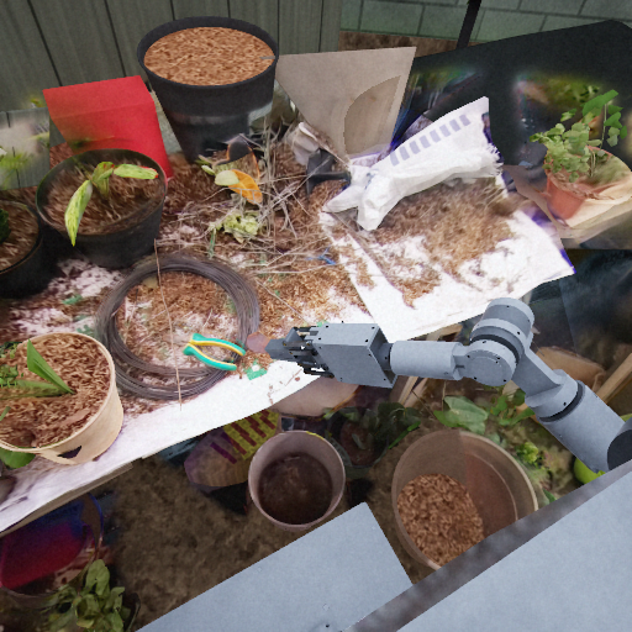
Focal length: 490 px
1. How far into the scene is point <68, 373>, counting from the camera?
72.1 centimeters
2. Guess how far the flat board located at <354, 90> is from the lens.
116.6 centimeters
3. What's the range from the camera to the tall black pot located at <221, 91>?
100.1 centimeters
